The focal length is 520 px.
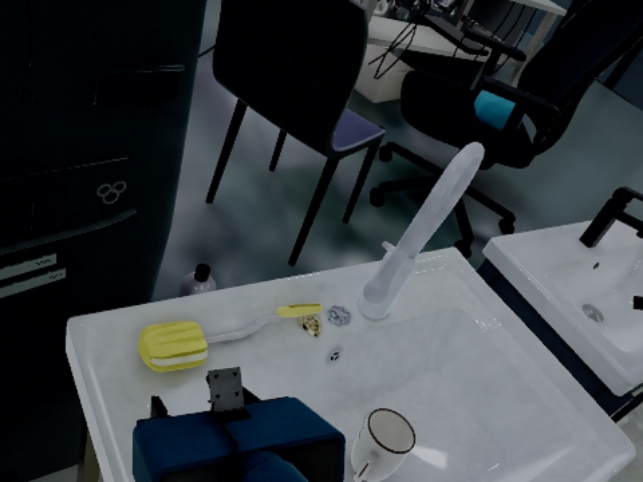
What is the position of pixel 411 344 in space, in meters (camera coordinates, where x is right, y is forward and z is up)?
(0.161, 0.918, -0.185)

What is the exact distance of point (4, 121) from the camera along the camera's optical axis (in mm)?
589

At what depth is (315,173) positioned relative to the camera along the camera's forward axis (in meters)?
2.03

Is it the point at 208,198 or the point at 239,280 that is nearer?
the point at 239,280

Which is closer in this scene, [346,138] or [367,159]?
[346,138]

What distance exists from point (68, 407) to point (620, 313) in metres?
1.34

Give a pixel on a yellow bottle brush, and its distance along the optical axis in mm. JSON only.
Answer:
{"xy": [168, 343], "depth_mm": 627}

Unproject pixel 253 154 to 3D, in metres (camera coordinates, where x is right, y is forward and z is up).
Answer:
(-0.255, 1.984, 0.327)

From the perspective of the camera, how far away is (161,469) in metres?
0.34

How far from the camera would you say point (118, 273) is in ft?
2.99

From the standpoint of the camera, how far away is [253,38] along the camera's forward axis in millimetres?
1221

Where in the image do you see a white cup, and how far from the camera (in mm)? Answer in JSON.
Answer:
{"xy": [395, 437], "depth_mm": 805}

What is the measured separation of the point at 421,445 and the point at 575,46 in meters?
1.58

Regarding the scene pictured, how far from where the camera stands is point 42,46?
560 mm

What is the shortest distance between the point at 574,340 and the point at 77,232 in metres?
0.91

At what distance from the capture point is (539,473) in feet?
2.42

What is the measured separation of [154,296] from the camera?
1337 millimetres

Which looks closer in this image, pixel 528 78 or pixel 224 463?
pixel 224 463

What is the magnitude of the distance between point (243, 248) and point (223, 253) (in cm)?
7.0
